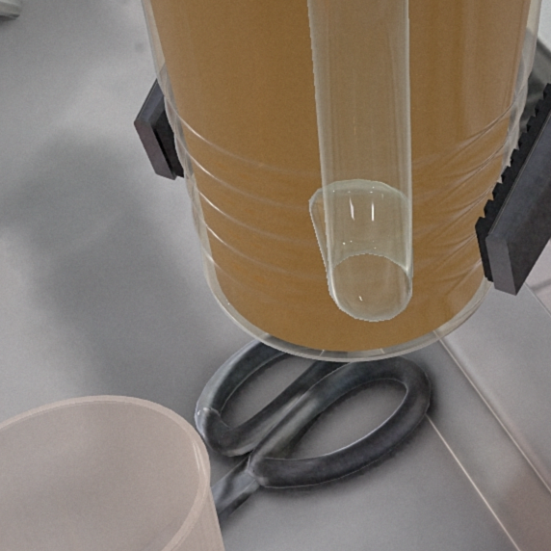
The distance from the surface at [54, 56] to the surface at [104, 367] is 24 centimeters.
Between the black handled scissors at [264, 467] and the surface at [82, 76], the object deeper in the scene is the surface at [82, 76].
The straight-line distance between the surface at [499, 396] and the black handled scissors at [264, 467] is 9 centimeters.
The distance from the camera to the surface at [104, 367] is 77 centimeters.
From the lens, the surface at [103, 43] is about 96 centimeters away.
